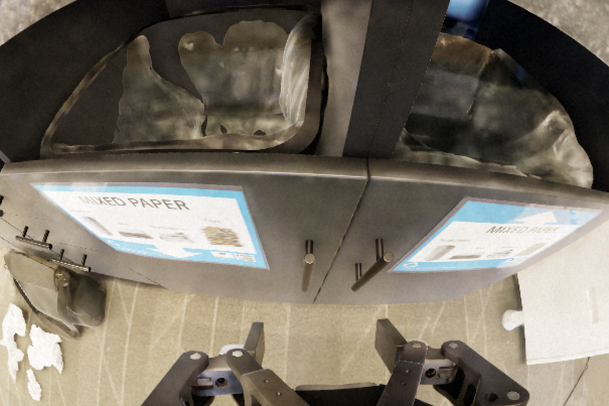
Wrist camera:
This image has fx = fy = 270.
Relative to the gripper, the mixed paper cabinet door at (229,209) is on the left.
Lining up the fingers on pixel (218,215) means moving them 9.0 cm to the left and 7.3 cm up.
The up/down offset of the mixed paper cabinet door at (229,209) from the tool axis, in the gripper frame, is 7.9 cm up.
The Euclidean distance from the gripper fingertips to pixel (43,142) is 41.1 cm.
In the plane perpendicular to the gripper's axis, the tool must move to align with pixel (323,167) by 0.5 cm to the right and 11.0 cm up.
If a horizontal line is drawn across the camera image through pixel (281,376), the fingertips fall above it.
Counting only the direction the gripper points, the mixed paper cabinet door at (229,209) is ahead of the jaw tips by 8.1 cm.
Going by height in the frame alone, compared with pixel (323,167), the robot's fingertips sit lower.
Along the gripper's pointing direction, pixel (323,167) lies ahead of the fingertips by 3.4 cm.
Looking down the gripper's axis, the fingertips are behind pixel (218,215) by 9.4 cm.
